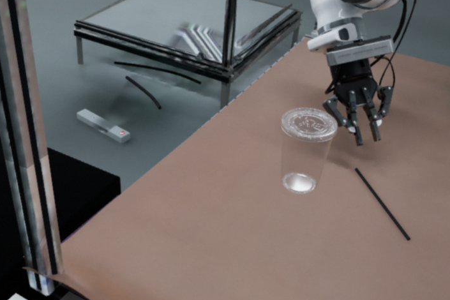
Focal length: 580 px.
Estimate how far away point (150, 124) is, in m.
2.657
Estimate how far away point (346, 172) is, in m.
1.167
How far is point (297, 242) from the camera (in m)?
0.999
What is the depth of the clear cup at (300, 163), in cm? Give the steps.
Physical size ≈ 7.8 cm
Edge pixels: (281, 160), (323, 167)
Size in the image = √((323 − 281)² + (167 − 160)²) = 43 px
Depth = focal length × physical size / size in the image = 580 × 7.8 / 43 = 105.2 cm
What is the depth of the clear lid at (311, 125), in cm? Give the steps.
Physical size ≈ 9.9 cm
Edge pixels: (281, 120), (336, 129)
Size in the image = √((336 − 281)² + (129 − 120)²) = 56 px
Depth = focal length × physical size / size in the image = 580 × 9.9 / 56 = 102.5 cm
